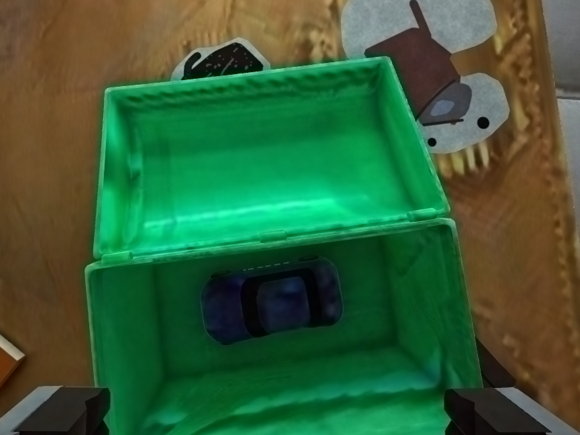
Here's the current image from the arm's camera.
1. In the left-right direction, how far is the spot at pixel (497, 55) from the fingers in centimetres? A rough figure will do. Write numbers in words.
Right by thirteen centimetres
2. From the tips of the fingers, how far is it to the spot at pixel (334, 177) in centimetres? A rough figure will do. Write numbers in words.
Ten centimetres
3. Robot, how far forward along the gripper's pointing direction is the spot at pixel (497, 55) from your fingertips in centimetres? A rough figure will do. Write numbers in words.
Ten centimetres
